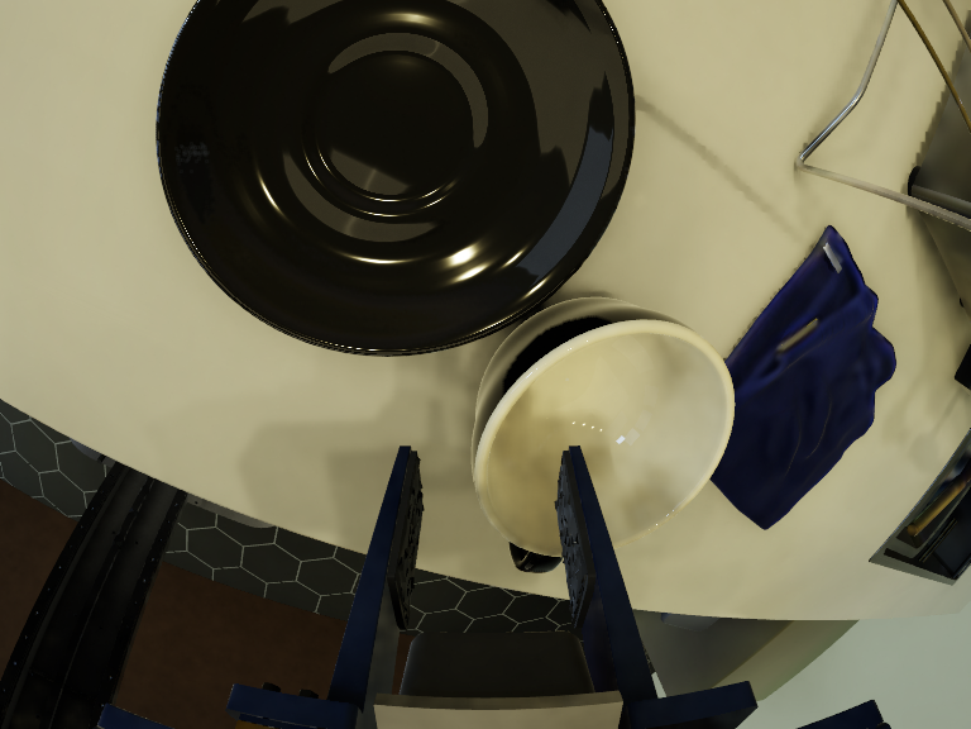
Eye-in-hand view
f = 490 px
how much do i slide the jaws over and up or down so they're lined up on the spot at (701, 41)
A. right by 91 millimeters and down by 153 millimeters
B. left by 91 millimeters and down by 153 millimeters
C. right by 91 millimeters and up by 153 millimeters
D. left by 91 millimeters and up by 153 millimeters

C. right by 91 millimeters and up by 153 millimeters

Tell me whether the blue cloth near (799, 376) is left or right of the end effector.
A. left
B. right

B. right

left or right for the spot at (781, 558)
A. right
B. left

A. right

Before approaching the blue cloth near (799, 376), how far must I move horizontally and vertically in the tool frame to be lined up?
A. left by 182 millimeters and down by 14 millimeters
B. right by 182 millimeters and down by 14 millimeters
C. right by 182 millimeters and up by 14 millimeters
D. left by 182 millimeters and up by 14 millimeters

B. right by 182 millimeters and down by 14 millimeters

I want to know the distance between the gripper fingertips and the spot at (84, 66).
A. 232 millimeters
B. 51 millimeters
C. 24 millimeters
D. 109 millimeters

A. 232 millimeters

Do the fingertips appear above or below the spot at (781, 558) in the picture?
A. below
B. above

B. above

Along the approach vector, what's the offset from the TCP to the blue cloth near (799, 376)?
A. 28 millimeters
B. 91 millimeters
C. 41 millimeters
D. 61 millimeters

B. 91 millimeters

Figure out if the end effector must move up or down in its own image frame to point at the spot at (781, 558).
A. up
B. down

B. down

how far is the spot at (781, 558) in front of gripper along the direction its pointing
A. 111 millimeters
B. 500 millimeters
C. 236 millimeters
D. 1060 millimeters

A. 111 millimeters

